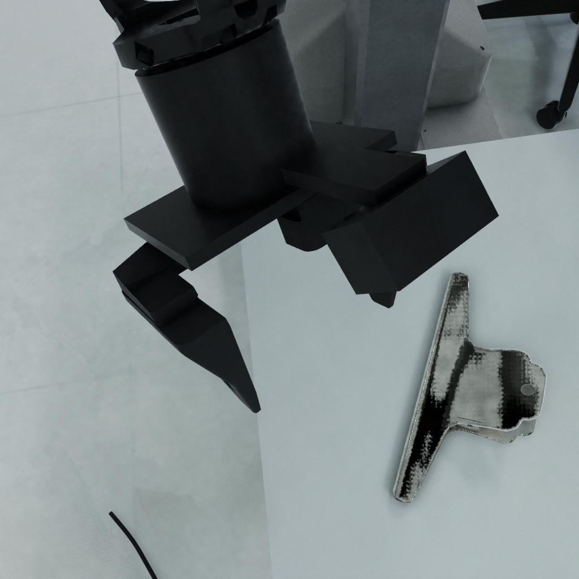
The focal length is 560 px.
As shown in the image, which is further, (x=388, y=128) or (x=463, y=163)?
(x=388, y=128)

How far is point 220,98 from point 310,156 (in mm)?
36

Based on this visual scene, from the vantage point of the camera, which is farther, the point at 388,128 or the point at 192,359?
the point at 388,128

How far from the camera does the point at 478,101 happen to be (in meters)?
1.147

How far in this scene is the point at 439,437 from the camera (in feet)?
1.250

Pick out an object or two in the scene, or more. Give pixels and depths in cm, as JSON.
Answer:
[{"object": "silver metal clip", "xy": [500, 400], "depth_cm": 37.0}]

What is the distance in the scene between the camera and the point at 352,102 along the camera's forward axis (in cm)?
93.4

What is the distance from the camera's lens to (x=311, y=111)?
1.112 metres

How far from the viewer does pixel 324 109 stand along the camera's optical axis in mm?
1113

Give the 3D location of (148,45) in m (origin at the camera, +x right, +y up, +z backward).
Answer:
(-0.045, 0.079, -0.180)

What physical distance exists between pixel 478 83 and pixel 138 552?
1.121 meters

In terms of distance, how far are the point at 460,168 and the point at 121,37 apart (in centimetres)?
13.3

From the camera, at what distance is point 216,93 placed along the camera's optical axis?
0.618 feet

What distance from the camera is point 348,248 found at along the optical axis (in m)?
0.161

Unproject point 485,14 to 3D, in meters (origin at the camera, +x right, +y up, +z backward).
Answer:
(0.509, 0.713, -1.447)

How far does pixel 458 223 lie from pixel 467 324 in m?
0.270

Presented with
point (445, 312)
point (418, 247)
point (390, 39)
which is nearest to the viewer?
point (418, 247)

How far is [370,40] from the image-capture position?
2.572 feet
